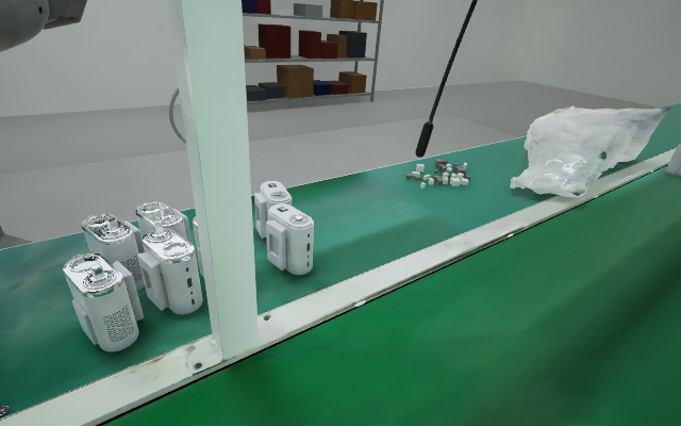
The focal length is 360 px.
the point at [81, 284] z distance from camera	339mm
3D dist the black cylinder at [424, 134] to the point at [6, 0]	514mm
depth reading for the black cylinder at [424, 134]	413mm
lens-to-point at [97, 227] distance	423mm
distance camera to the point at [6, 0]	428mm
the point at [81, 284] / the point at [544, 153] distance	863mm
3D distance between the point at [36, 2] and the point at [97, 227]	326mm
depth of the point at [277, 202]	514mm
